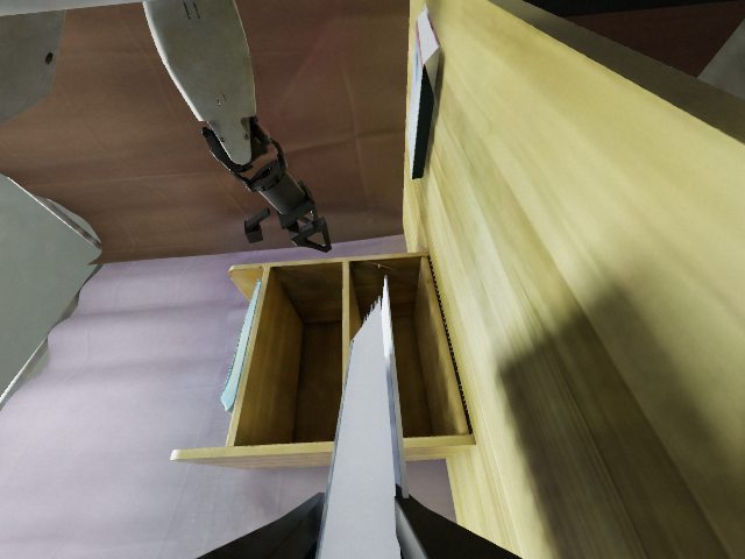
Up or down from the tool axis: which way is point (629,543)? down
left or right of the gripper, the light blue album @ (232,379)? left
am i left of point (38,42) no
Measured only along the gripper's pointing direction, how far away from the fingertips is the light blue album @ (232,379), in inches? 12.2 inches
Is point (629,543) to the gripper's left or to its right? right
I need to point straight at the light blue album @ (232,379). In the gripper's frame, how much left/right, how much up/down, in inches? left: 8.1 inches, down: 1.1 inches
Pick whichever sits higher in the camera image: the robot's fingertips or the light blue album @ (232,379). the light blue album @ (232,379)
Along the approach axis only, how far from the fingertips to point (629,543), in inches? 1.1 inches
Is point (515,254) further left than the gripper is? no
